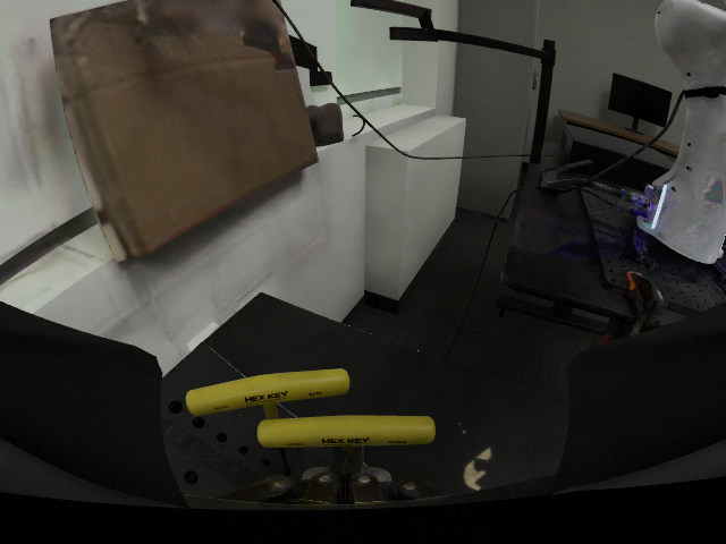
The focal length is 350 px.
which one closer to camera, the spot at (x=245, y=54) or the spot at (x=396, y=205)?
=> spot at (x=245, y=54)
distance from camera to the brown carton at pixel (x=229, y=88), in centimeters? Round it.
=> 56
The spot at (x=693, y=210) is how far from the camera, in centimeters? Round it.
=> 35
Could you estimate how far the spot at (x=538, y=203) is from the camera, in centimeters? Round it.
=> 62
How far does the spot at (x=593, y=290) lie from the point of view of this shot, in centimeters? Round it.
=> 39
